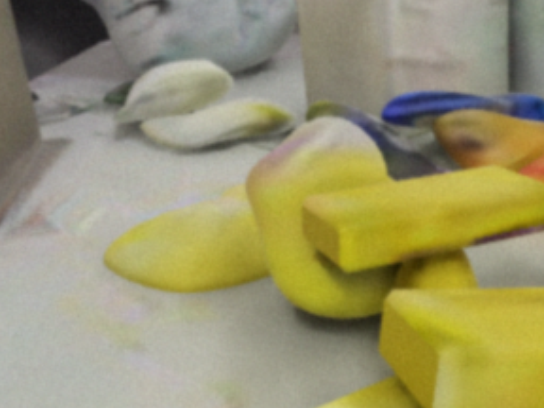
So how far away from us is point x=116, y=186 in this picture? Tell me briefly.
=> Approximately 446mm.
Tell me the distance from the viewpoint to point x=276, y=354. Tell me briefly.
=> Estimated at 224mm.
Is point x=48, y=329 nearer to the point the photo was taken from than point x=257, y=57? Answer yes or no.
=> Yes
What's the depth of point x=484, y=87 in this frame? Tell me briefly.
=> 502mm or so.
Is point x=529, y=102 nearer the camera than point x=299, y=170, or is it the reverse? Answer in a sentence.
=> That would be point x=299, y=170.
